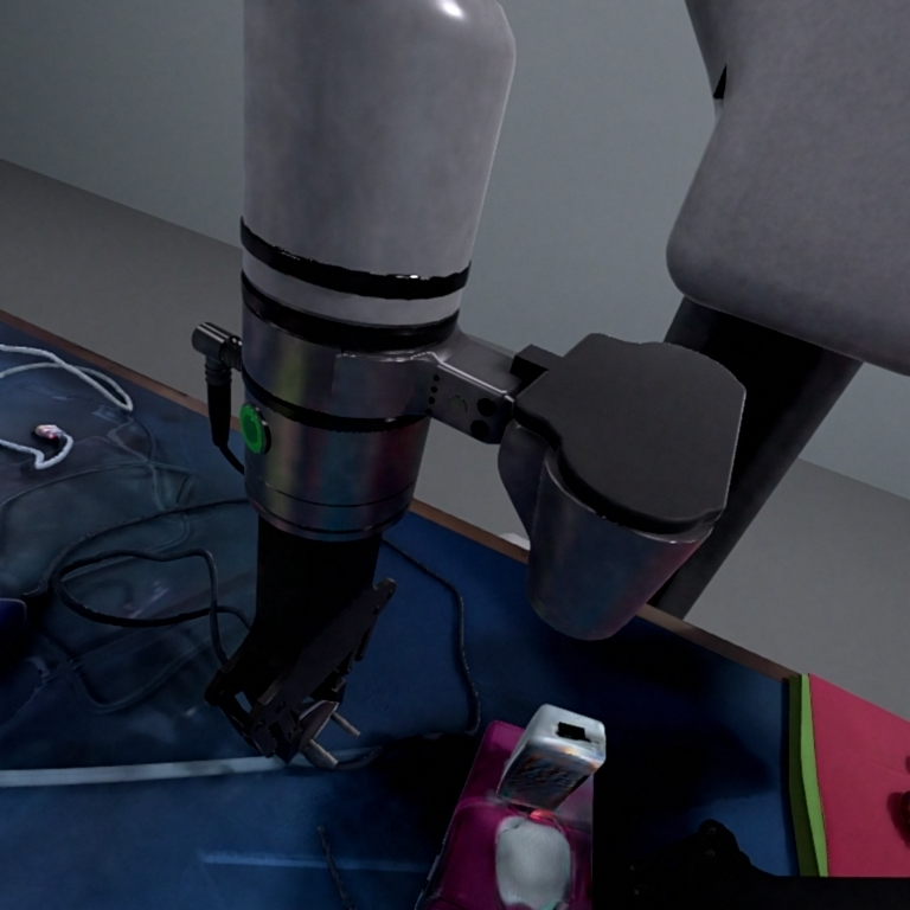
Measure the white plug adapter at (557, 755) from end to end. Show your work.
True size: about 5.2 cm
Edge pixels: (536, 807), (576, 713)
Size in the image = sqrt((576 - 536)^2 + (807 - 713)^2) = 102 px
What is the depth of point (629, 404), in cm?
12.9
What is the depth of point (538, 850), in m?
0.267
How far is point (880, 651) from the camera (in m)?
1.584
